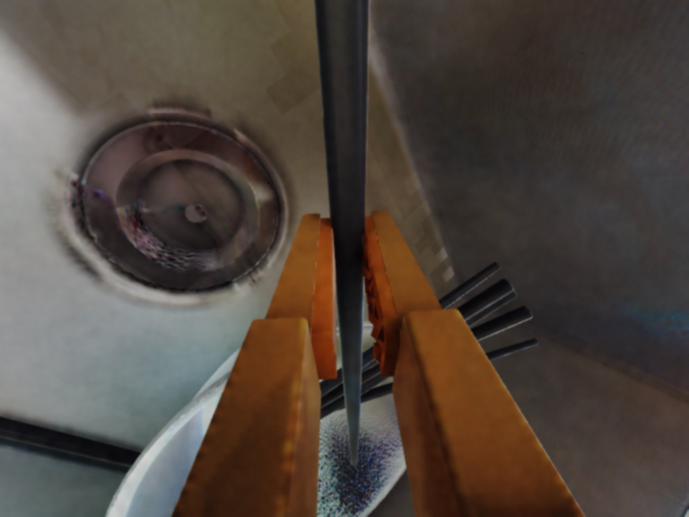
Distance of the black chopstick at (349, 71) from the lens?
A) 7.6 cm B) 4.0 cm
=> B)
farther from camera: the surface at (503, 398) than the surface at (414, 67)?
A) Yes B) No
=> B)
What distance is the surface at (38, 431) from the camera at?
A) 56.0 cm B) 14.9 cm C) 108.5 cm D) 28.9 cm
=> B)
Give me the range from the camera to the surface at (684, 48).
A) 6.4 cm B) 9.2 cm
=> B)
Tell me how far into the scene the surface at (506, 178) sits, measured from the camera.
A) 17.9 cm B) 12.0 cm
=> A)
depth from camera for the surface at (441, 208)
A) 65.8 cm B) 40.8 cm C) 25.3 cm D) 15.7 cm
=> C)
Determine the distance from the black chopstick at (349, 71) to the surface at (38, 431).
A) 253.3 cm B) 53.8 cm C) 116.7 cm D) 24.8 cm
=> D)
